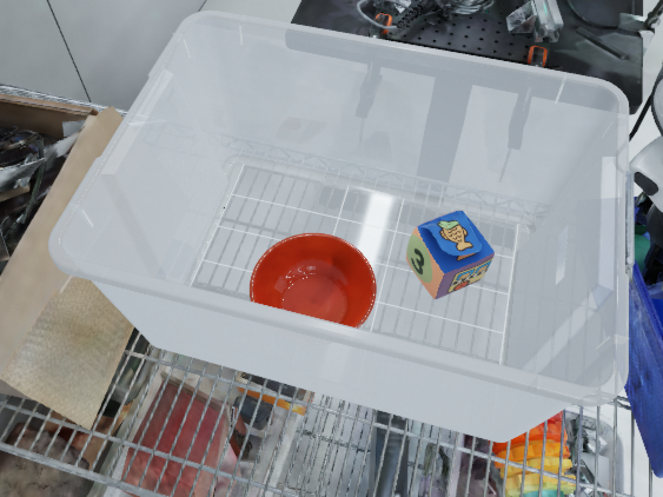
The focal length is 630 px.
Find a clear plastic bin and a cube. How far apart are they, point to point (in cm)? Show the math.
Clear plastic bin: pixel (423, 120), depth: about 83.7 cm
Cube: pixel (445, 266), depth: about 78.6 cm
Offset across the image: about 19.0 cm
Depth offset = 83.7 - 78.6 = 5.1 cm
Distance = sqrt(offset across the image^2 + depth offset^2) = sqrt(19.0^2 + 5.1^2) = 19.7 cm
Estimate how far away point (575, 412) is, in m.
1.215
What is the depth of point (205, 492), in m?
1.010
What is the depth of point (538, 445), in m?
1.067
